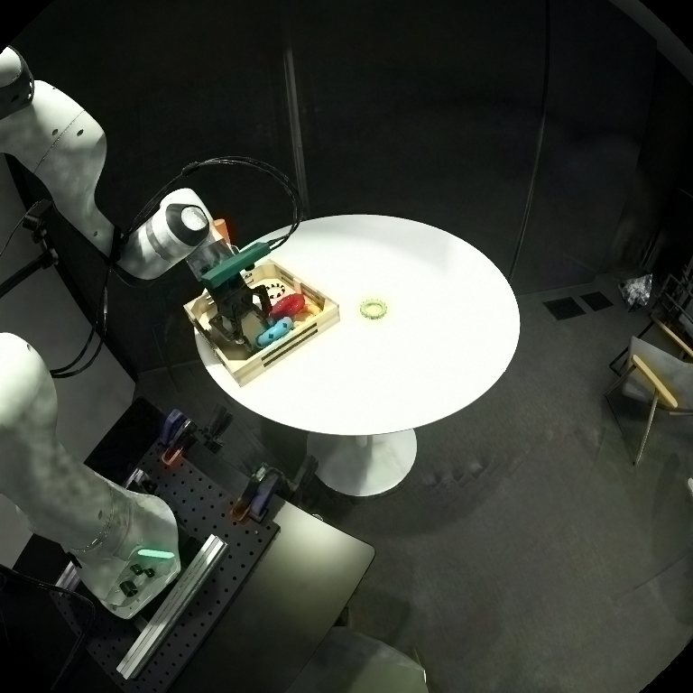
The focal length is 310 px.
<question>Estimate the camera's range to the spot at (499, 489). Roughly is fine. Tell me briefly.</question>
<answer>About 1.39 m from the camera.</answer>
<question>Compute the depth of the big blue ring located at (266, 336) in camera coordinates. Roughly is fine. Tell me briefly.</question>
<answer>Around 0.62 m.</answer>
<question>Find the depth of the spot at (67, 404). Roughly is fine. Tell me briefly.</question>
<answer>Around 1.17 m.</answer>
